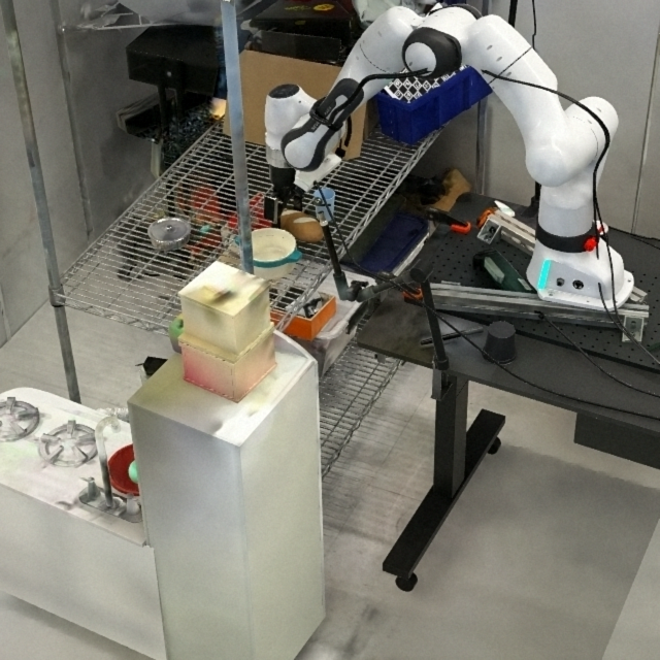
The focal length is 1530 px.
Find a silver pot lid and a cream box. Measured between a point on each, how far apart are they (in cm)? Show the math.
Silver pot lid: at (165, 229), depth ≈ 350.1 cm
Cream box: at (215, 308), depth ≈ 279.2 cm
Offset in the image plane ≈ 25.5 cm
Depth offset = 350.1 − 279.2 = 70.9 cm
Distance = √(offset in the image plane² + depth offset²) = √(25.5² + 70.9²) = 75.3 cm
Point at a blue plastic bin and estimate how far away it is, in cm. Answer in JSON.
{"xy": [444, 99], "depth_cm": 380.5}
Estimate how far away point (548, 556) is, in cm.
371.1
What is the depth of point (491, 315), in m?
3.205
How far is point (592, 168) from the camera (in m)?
3.046
